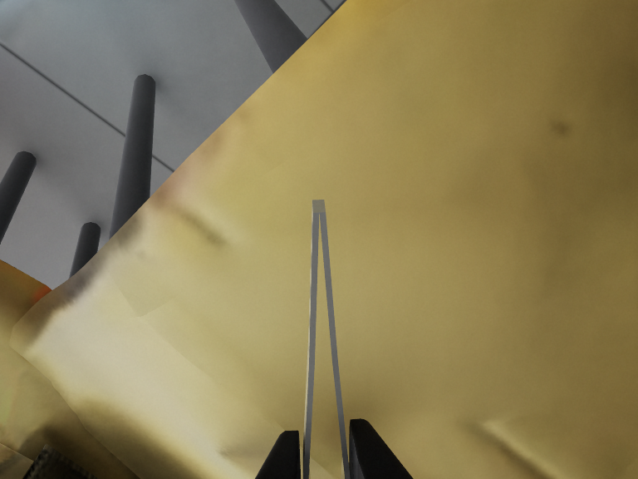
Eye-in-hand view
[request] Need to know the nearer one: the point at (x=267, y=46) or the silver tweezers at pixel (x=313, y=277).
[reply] silver tweezers at pixel (x=313, y=277)
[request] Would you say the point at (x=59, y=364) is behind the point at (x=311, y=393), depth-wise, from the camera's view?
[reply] yep
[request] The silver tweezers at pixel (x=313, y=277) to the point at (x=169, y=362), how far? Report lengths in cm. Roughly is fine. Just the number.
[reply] 10
